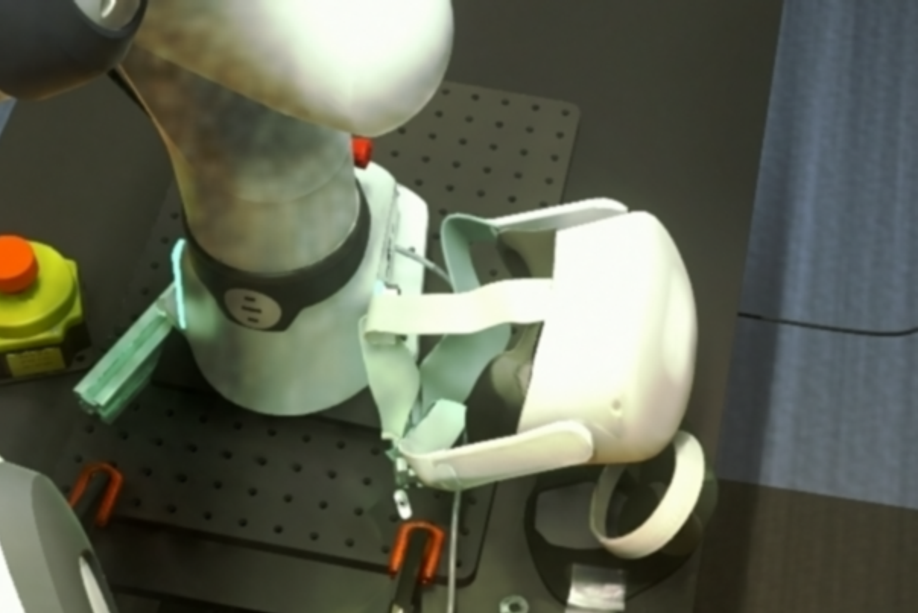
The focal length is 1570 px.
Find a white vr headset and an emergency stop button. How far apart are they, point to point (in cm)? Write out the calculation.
White vr headset: at (552, 396), depth ~ 93.4 cm
Emergency stop button: at (44, 312), depth ~ 111.1 cm
Difference in the image plane ~ 36.5 cm
Depth difference = 111.1 - 93.4 = 17.7 cm
Total distance = sqrt(difference in the image plane**2 + depth difference**2) = sqrt(36.5**2 + 17.7**2) = 40.6 cm
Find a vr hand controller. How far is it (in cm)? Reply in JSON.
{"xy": [648, 519], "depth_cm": 98.9}
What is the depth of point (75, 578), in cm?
50.1
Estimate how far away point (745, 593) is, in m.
2.048
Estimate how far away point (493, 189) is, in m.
1.257
